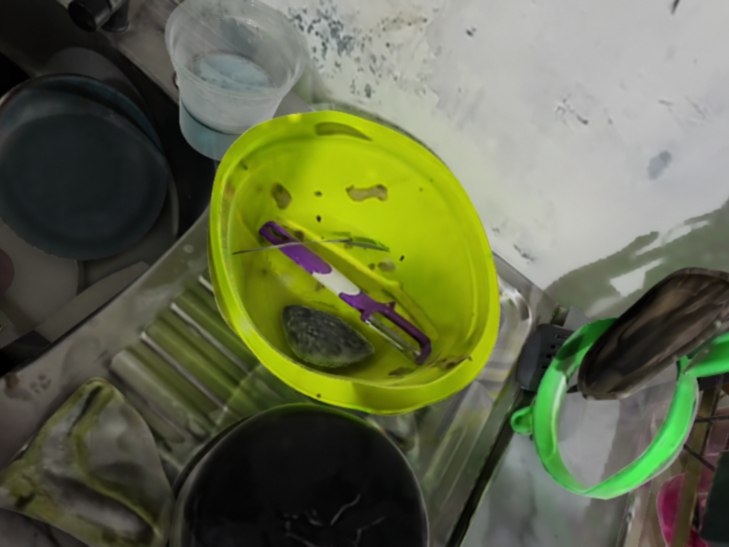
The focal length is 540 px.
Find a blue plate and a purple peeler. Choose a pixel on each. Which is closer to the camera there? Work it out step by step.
Blue plate: at (90, 197), depth ≈ 56.3 cm
Purple peeler: at (330, 282), depth ≈ 45.0 cm
Compare the depths: 45.0 < 56.3
Closer: purple peeler
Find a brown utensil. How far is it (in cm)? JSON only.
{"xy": [644, 337], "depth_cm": 38.8}
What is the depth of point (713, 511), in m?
0.30
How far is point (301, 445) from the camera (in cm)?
32.8
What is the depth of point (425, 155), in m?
0.47
